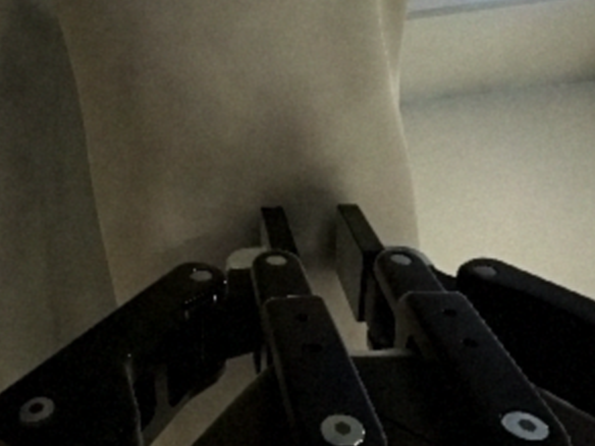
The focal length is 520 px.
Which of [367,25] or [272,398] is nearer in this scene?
[272,398]

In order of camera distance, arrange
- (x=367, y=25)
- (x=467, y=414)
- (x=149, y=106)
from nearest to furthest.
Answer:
1. (x=467, y=414)
2. (x=149, y=106)
3. (x=367, y=25)

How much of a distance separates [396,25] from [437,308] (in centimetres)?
16.0

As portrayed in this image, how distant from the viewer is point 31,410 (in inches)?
3.07

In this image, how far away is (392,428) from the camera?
0.085 metres

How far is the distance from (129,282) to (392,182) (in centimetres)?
10.2

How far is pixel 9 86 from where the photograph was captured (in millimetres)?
267

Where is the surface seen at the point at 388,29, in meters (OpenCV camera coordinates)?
(0.037, -0.080, 0.219)

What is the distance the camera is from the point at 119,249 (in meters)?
0.180

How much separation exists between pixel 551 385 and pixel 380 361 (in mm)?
44

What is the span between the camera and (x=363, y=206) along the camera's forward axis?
0.183 metres

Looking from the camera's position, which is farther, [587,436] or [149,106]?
[149,106]

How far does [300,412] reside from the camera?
7.8cm

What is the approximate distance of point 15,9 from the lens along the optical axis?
0.287 m

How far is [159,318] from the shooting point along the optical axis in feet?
0.336

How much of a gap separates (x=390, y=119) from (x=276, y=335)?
0.113 metres

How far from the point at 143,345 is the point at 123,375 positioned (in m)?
0.010

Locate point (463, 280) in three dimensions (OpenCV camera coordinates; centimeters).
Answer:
(3.8, 1.3, 12.7)

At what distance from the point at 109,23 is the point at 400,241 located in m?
0.132

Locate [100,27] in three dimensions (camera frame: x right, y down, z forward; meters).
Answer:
(-0.054, -0.054, 0.136)

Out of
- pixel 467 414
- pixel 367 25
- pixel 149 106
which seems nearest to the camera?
pixel 467 414

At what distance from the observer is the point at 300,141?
0.154 meters
